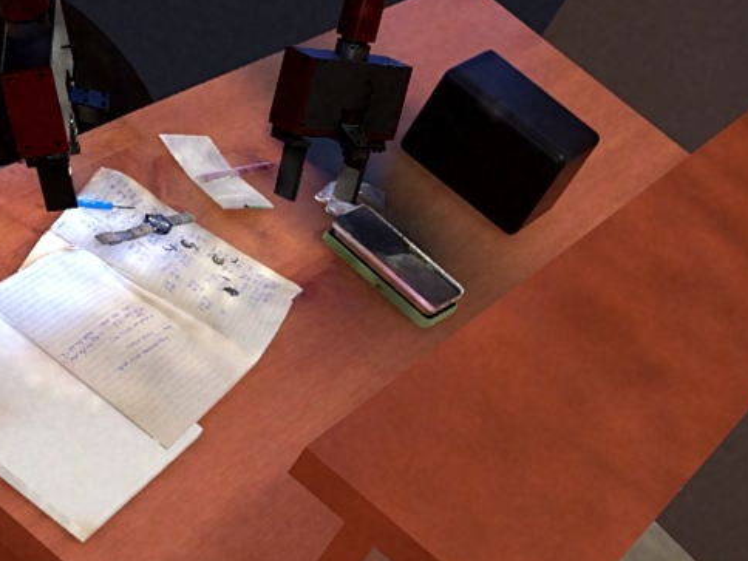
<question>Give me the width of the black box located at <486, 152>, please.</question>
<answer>0.22 m.</answer>
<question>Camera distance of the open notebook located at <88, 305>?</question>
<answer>2.05 m.</answer>
